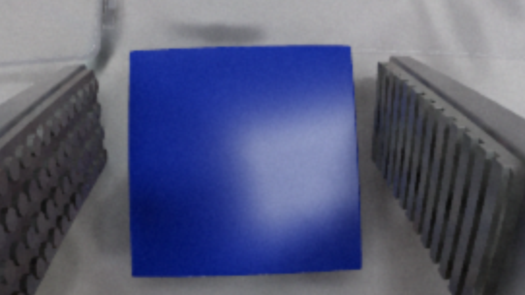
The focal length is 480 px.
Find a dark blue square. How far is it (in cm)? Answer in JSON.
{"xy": [248, 119], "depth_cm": 10.1}
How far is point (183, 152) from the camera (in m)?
0.100
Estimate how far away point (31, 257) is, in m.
0.062
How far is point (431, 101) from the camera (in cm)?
7.1
